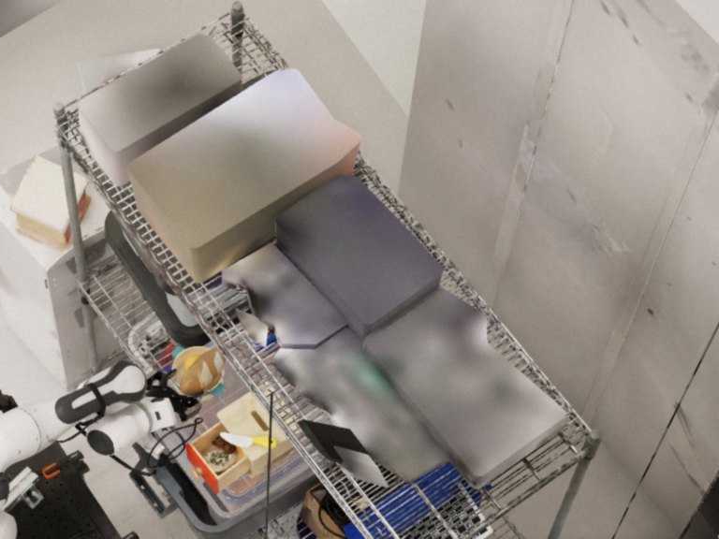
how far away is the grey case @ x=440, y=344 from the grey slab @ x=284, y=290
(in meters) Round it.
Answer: approximately 0.4 m
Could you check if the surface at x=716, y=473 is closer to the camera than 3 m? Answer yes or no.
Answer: no
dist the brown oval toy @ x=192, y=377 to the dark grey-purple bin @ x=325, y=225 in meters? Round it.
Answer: approximately 0.6 m
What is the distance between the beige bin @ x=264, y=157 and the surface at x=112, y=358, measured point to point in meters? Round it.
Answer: approximately 1.6 m
